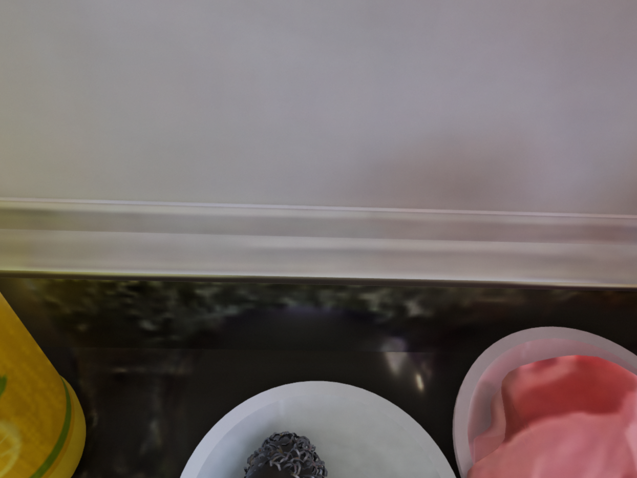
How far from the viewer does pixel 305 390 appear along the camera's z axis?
0.731ft

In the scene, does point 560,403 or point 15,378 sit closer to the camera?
point 15,378

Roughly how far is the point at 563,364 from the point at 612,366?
0.052ft

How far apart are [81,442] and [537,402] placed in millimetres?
168

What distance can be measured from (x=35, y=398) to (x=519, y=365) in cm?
17.8

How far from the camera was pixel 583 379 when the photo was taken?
8.29 inches

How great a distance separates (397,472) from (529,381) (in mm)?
58

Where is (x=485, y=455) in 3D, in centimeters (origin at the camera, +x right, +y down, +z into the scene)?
(5.7, 7.4, 21.3)

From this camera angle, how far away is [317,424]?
23.4 cm

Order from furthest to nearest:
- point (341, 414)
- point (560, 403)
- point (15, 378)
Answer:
point (341, 414), point (560, 403), point (15, 378)

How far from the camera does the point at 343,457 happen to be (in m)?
0.238

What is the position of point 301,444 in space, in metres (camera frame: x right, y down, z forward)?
(-0.006, 0.070, 0.211)

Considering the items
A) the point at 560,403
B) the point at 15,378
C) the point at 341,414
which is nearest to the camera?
the point at 15,378

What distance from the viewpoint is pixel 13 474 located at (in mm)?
200

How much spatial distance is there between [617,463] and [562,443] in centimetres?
1.6

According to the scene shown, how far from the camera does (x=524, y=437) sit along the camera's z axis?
0.203m

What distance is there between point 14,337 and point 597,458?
0.578ft

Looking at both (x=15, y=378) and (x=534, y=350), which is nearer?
(x=15, y=378)

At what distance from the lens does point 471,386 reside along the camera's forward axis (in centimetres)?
22.7

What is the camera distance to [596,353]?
0.796 feet

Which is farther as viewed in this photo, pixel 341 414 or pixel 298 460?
pixel 341 414

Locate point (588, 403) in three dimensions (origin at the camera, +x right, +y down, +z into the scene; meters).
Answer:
(0.088, 0.054, 0.203)

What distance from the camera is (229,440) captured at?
0.216 meters
